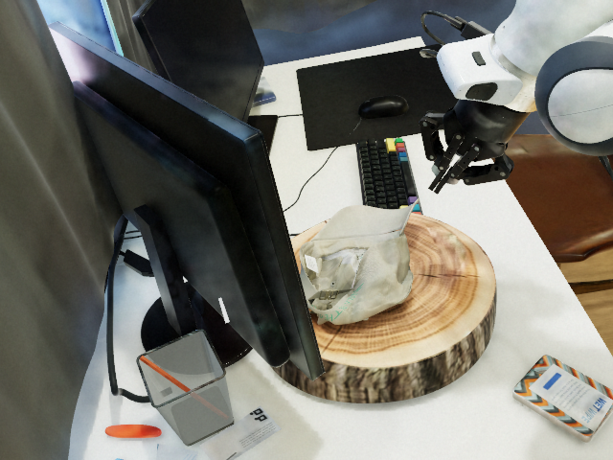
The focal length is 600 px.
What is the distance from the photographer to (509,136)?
0.681 m

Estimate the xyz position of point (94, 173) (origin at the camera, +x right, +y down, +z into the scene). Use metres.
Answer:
(-0.325, -0.086, 0.910)

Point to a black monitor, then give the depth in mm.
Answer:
(153, 148), 675 mm

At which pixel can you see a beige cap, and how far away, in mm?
(361, 247), 915 mm

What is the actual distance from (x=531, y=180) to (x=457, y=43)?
3.341ft

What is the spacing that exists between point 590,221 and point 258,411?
956 mm

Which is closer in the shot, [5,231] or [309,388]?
[5,231]

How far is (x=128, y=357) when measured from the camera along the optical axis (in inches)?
36.12

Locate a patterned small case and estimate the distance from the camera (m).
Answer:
(531, 377), 0.763 m

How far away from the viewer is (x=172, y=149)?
666 millimetres

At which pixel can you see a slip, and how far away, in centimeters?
(253, 424), 78.7 centimeters

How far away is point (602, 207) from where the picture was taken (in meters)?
1.451

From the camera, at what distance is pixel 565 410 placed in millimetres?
718

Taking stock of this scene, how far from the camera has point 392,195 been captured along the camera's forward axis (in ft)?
3.575

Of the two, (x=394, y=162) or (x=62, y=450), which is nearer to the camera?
(x=62, y=450)

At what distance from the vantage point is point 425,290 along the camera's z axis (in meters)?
0.832

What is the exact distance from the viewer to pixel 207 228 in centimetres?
63.4

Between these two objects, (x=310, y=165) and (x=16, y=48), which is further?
(x=310, y=165)

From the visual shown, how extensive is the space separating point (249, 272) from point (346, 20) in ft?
4.325

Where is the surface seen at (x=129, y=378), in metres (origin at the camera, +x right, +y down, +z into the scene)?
(-0.263, 0.220, 0.886)

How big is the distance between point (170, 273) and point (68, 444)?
259mm
